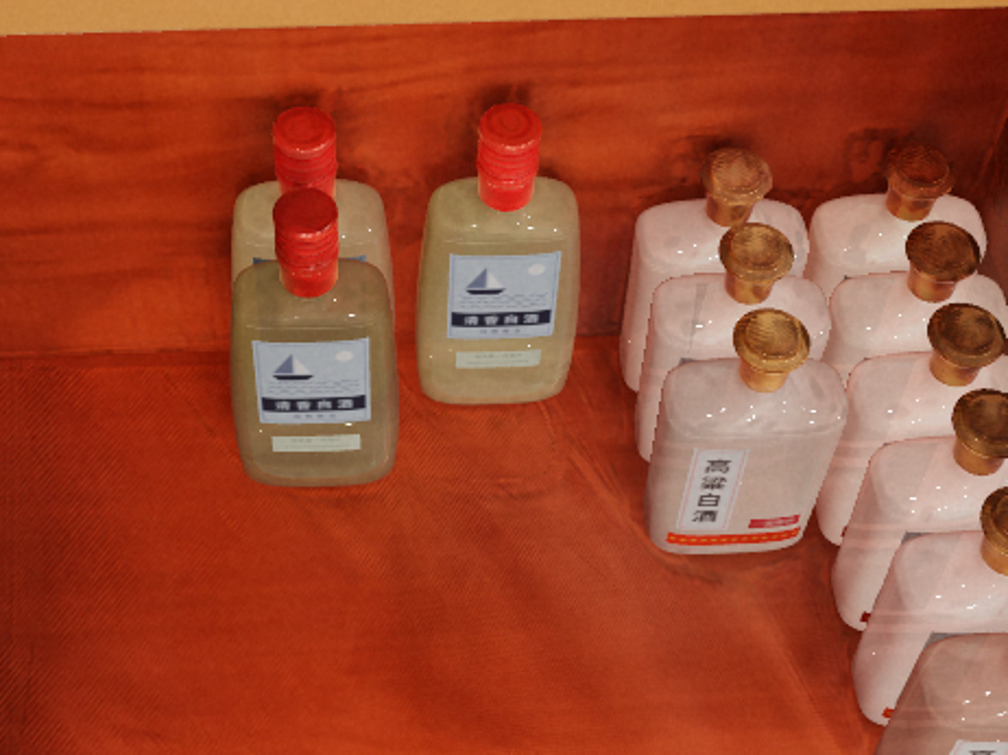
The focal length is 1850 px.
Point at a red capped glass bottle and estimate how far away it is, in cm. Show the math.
Pixel: (286, 372)
Opposite edges: (229, 372), (396, 372)
Apparent size = 396 - 229 = 167 px
Real size: about 6.2 cm
Distance = focal length * real size / apparent size = 1850 * 6.2 / 167 = 68.7 cm
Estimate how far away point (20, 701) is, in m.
0.688
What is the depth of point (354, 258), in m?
0.690
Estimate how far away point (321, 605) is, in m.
0.715
